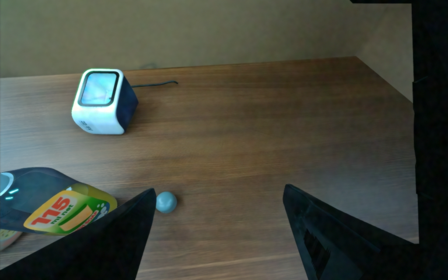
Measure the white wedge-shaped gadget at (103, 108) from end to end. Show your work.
True size ≈ 14.6 cm
Edges: (96, 133), (116, 69)
Size in the image = √((116 − 96)² + (133 − 69)²) = 67 px
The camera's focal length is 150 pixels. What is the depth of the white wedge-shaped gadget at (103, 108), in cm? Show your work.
Distance = focal length × true size ÷ size in the image = 150 × 14.6 ÷ 67 = 32.7 cm
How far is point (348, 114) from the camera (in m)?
0.379
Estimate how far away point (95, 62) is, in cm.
46.4
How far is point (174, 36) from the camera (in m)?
0.434
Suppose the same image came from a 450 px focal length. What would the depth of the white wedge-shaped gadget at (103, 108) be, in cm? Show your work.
Distance = focal length × true size ÷ size in the image = 450 × 14.6 ÷ 67 = 98.1 cm
